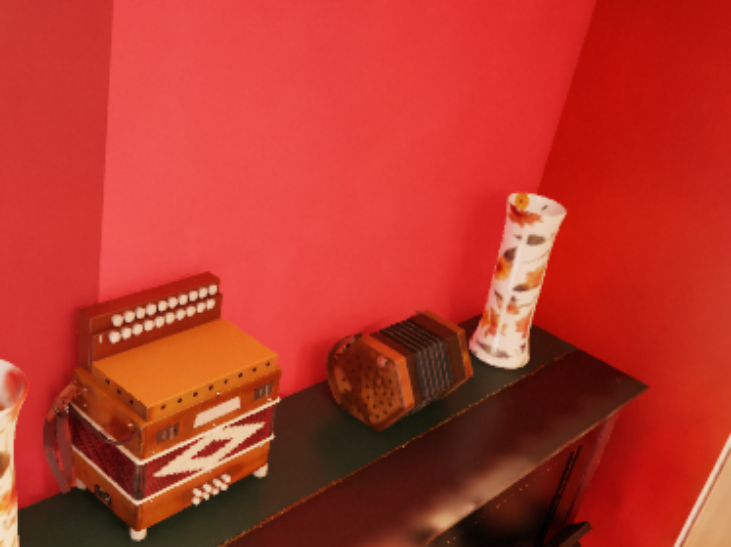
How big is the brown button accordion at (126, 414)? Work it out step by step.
True size ≈ 34.9 cm
Edges: (46, 457), (263, 344)
Size in pixels = √((263 − 46)² + (457 − 344)²) = 245 px
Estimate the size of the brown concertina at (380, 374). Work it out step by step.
True size ≈ 26.3 cm
Edges: (335, 398), (463, 330)
Size in pixels = √((463 − 335)² + (398 − 330)²) = 145 px
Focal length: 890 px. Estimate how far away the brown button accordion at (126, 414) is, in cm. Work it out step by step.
Depth = focal length × true size ÷ size in pixels = 890 × 34.9 ÷ 245 = 126.8 cm
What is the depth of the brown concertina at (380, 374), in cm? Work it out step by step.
Depth = focal length × true size ÷ size in pixels = 890 × 26.3 ÷ 145 = 161.4 cm
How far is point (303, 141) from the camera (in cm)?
138.3
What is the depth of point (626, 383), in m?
1.884
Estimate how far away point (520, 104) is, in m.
1.831
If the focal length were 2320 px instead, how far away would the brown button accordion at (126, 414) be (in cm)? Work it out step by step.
Depth = focal length × true size ÷ size in pixels = 2320 × 34.9 ÷ 245 = 330.5 cm
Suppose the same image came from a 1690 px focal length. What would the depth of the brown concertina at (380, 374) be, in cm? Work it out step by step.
Depth = focal length × true size ÷ size in pixels = 1690 × 26.3 ÷ 145 = 306.5 cm
